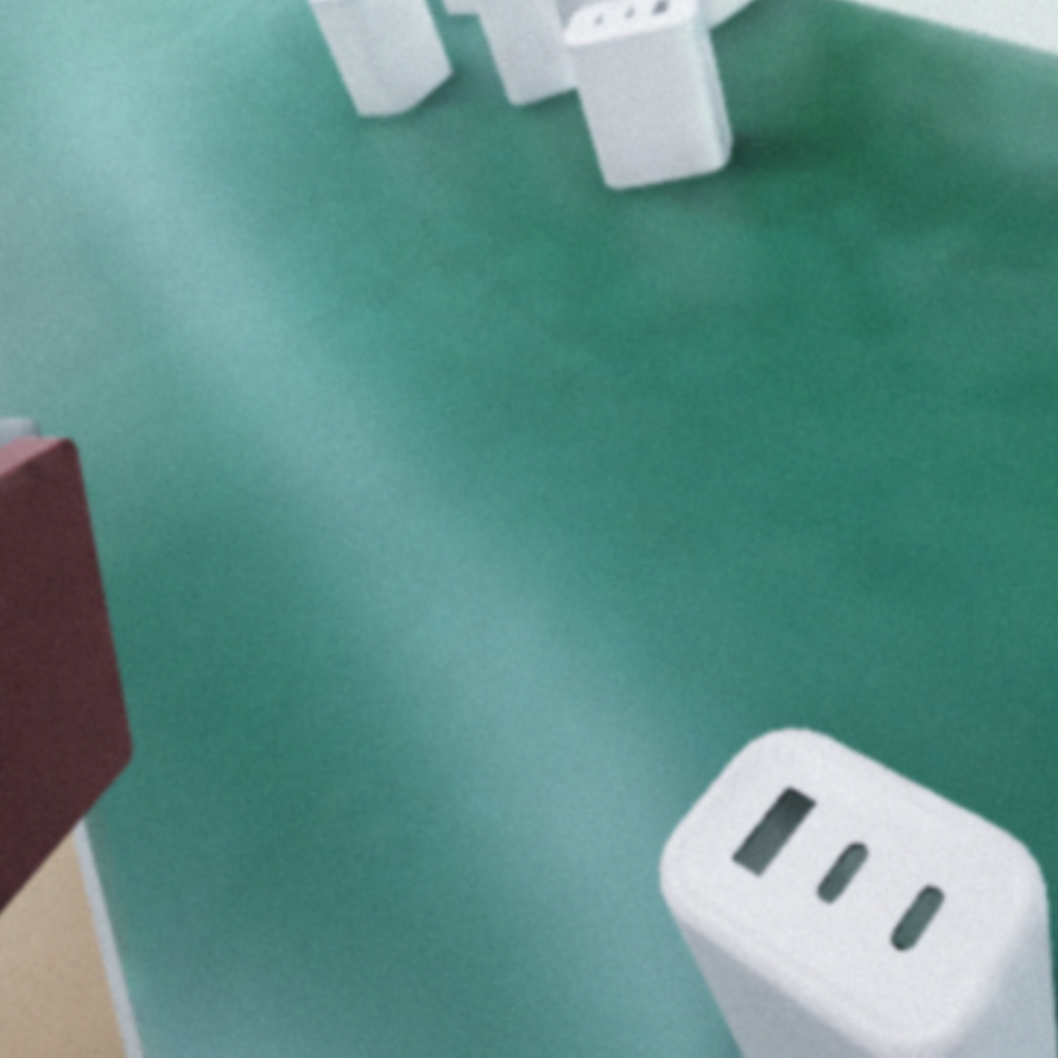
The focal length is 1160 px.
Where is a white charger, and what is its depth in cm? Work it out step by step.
Pixel: (372, 1)
Endpoints: (333, 57), (429, 14)
Apparent span = √((429 - 333)² + (57 - 14)²) = 105 px
Actual span ≈ 4.5 cm
Distance = focal length · actual span / apparent span = 1160 · 4.5 / 105 = 49.7 cm
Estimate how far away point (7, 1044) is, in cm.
30.7
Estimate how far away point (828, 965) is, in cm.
12.9
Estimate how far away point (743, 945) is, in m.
0.132
